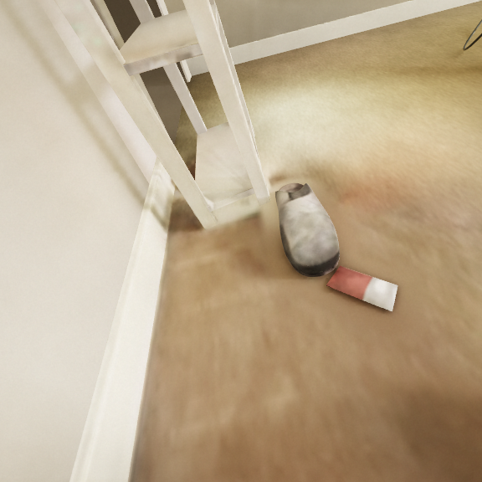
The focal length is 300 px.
- The red white rectangular block at pixel (369, 292), length end to end? Answer in a sentence.
- The longest side of the red white rectangular block at pixel (369, 292) is approximately 11.0 cm.
- Camera-to-grey slipper at pixel (304, 247) range? Answer in a sentence.
- In this image, the depth of the grey slipper at pixel (304, 247) is roughly 54.9 cm.
- Could you tell me the width of the grey slipper at pixel (304, 247)? Answer in a sentence.
- The true width of the grey slipper at pixel (304, 247) is 10.5 cm.
- What is the distance between the camera and the red white rectangular block at pixel (369, 292)? Answer in a sentence.
- The red white rectangular block at pixel (369, 292) appears at a camera distance of 49.6 cm.
- Distance between the red white rectangular block at pixel (369, 292) and the grey slipper at pixel (304, 247) please
Answer in a sentence.
- The actual distance between the red white rectangular block at pixel (369, 292) and the grey slipper at pixel (304, 247) is close to 13.9 cm.
